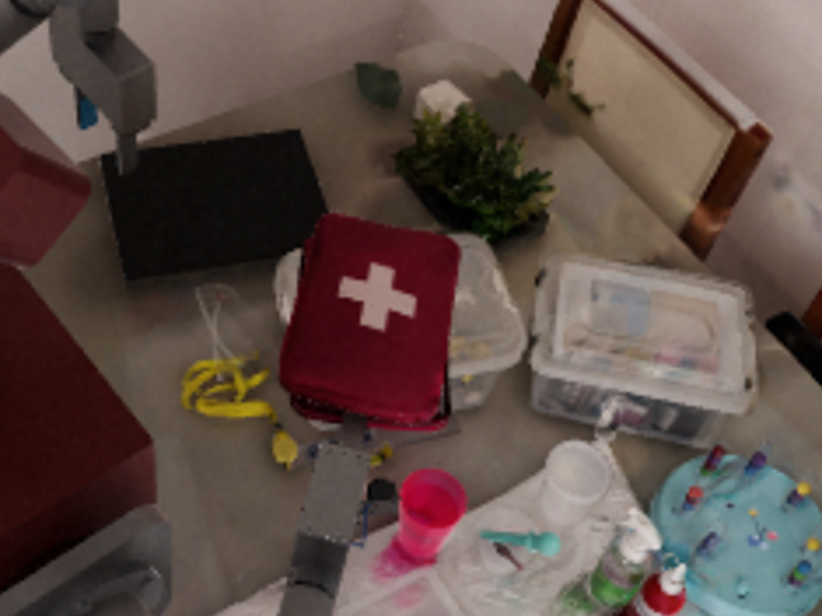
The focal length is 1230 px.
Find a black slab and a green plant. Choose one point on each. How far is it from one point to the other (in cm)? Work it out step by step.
Black slab: at (162, 211), depth ≈ 152.2 cm
Green plant: at (452, 190), depth ≈ 151.2 cm
Difference across the image ≈ 36.0 cm
Depth difference = 152.2 - 151.2 = 1.0 cm
Total distance = √(difference across the image² + depth difference²) = √(36.0² + 1.0²) = 36.0 cm
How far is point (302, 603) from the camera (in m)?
0.981
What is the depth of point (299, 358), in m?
1.107
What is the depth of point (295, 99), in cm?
170.0
